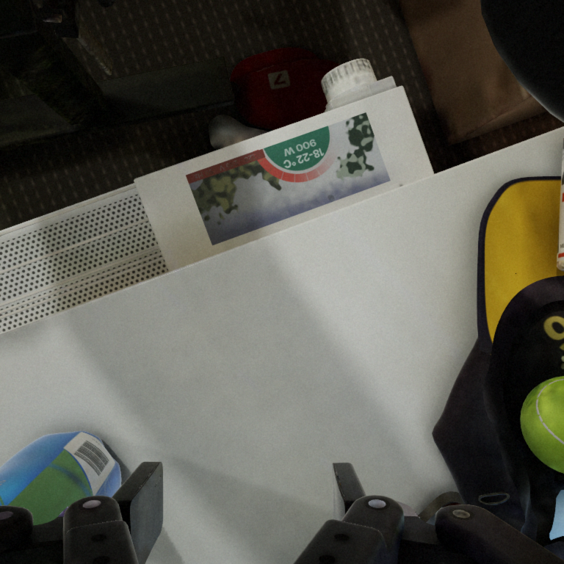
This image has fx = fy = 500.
the spot at pixel (150, 543)-to-spot at pixel (526, 499) depth gap	18.2 cm
the spot at pixel (20, 214) camera depth	110.5 cm
further back: the spot at pixel (52, 475) or the spot at pixel (239, 29)	the spot at pixel (239, 29)
